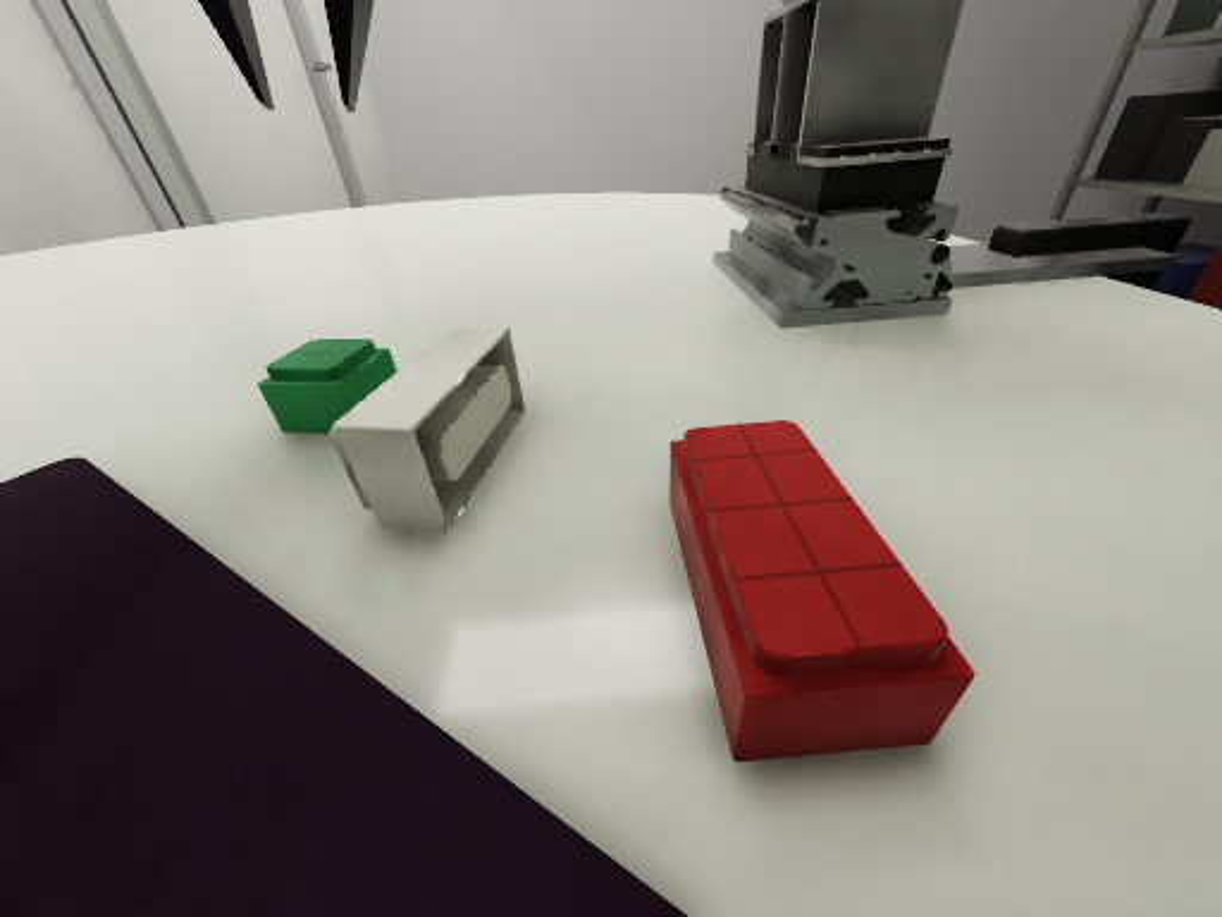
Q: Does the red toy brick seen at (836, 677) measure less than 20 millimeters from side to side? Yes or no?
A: no
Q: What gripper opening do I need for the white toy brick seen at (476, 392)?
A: 37 millimeters
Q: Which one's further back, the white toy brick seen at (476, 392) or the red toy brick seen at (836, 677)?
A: the white toy brick
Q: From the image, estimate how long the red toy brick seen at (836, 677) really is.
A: 63 millimeters
